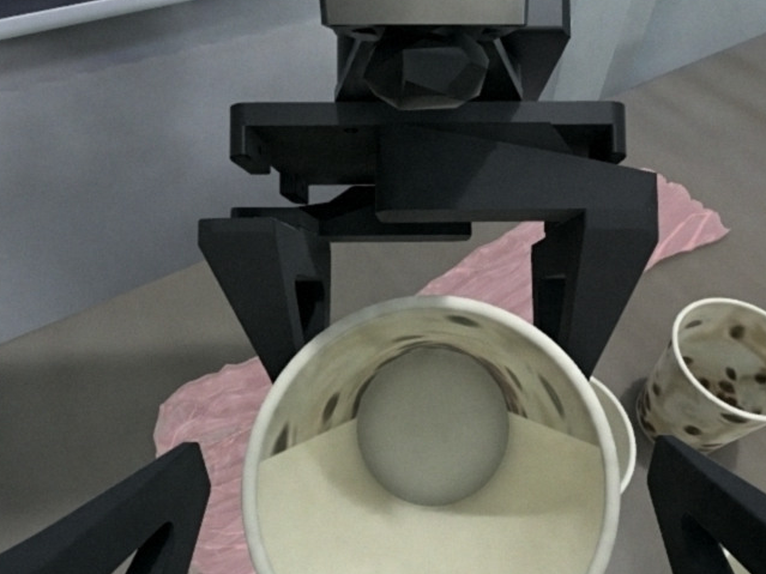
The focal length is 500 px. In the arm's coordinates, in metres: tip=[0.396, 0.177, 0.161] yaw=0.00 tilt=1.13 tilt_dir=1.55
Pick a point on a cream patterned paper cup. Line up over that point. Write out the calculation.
Cream patterned paper cup: at (492, 451)
Going straight down, the gripper lands at: (422, 533)
Gap right in the image ≈ 0.026 m
Gap up in the image ≈ 0.029 m
Image right, in the arm's axes = (cos(yaw), sin(yaw)) = (cos(0.00), sin(0.00)) = (1.000, 0.000)
Image up, in the arm's axes = (-sin(yaw), cos(yaw)) = (0.000, 1.000)
Move = gap right × image right + gap up × image up = 0.026 × (1.000, 0.000) + 0.029 × (0.000, 1.000) = (0.026, 0.029) m
New position = tip + move = (0.396, 0.177) + (0.026, 0.029) = (0.422, 0.206) m
Distance to move = √(0.026² + 0.029²) = 0.039 m
Lined up before the move (within 0.02 m)? 0.039 ≥ 0.02, so no
